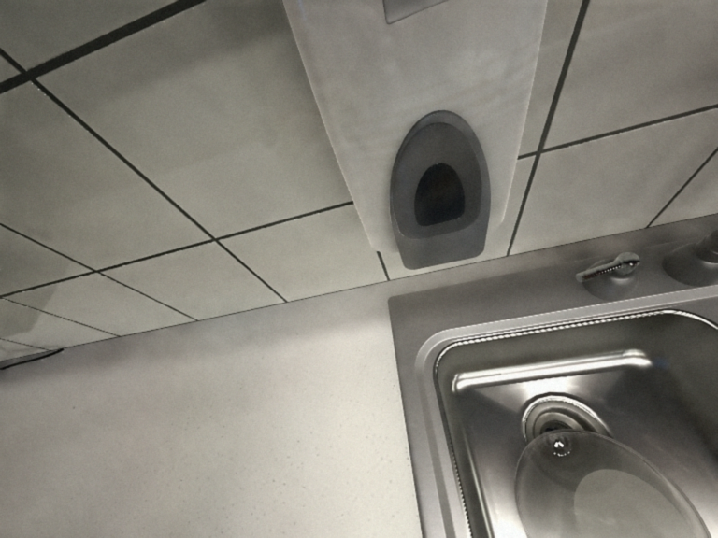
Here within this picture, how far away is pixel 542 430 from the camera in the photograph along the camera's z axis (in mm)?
472

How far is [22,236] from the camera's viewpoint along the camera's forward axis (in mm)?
336

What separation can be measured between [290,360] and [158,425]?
254 millimetres

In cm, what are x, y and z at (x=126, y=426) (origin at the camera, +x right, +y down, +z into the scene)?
(-41.3, 28.0, 48.5)

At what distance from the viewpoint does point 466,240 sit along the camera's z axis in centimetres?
23.1

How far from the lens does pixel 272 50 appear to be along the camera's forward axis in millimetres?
203

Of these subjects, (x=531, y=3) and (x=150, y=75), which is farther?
(x=150, y=75)

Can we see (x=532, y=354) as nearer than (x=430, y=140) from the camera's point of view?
No

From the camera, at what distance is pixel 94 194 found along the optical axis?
293 mm

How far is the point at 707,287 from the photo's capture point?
0.36 metres

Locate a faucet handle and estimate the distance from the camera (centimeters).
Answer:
(632, 261), 33.5 centimeters

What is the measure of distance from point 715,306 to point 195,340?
81.3 centimetres

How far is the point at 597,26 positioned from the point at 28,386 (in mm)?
1088

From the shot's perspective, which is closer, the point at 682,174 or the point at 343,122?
the point at 343,122

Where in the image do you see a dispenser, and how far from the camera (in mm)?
(433, 186), 183 mm

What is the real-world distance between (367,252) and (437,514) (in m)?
0.33

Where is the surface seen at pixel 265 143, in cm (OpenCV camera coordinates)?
(-9.0, -12.0, 26.2)

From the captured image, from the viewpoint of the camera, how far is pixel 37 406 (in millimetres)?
565

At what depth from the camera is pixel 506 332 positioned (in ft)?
1.32
